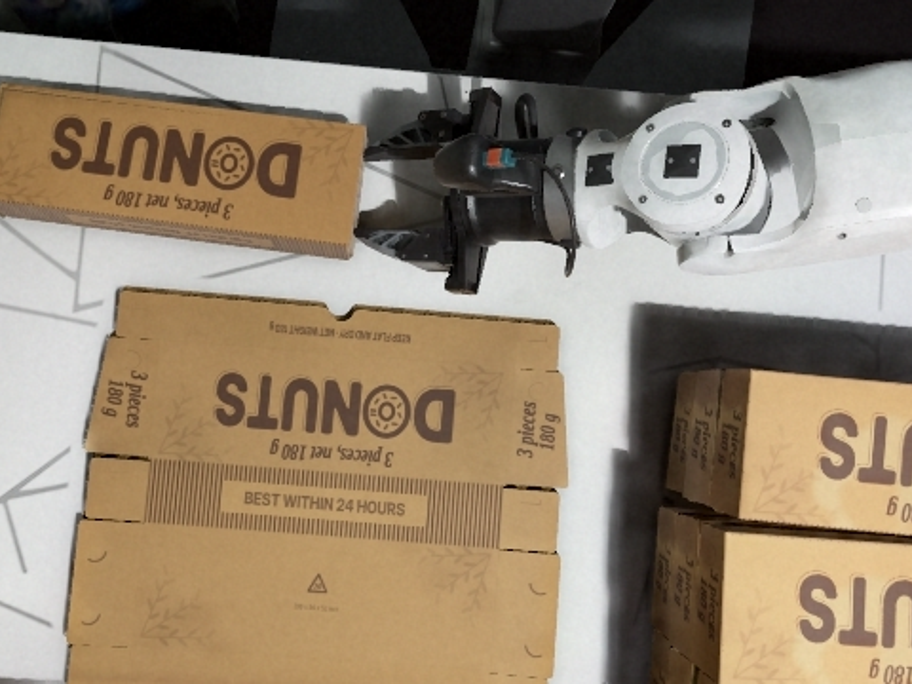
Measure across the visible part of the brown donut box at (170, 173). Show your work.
Real span ≈ 10.4 cm
Edges: (163, 237), (179, 102)
Span in pixels = sqrt((179 - 163)^2 + (237 - 102)^2) = 136 px
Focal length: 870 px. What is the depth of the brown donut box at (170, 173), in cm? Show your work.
Distance from the camera = focal length * real span / span in pixels = 870 * 10.4 / 136 = 66.5 cm
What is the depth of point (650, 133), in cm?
51.8
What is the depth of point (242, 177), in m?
0.658
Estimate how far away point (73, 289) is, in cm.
69.9
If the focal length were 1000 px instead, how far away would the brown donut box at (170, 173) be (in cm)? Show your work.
Distance from the camera = focal length * real span / span in pixels = 1000 * 10.4 / 136 = 76.5 cm
